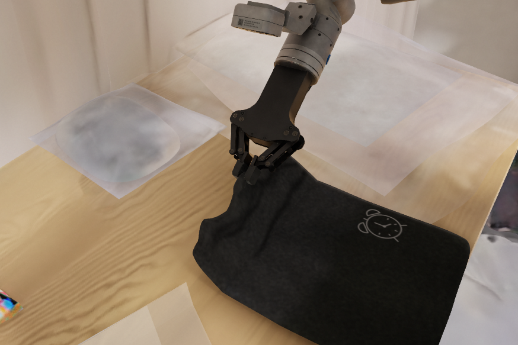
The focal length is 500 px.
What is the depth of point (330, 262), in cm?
54.1
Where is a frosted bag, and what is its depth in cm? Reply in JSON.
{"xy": [124, 135], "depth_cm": 70.7}
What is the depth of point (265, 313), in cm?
49.6
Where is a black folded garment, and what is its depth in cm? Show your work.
Pixel: (396, 276)
Edge pixels: (223, 212), (448, 319)
Size in the image = sqrt((448 - 223)**2 + (319 - 212)**2) = 249 px
Real size ~ 24.7 cm
Distance from the camera = focal length * real size / size in the image = 500 * 24.7 / 249 = 49.6 cm
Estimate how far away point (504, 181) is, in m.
1.416
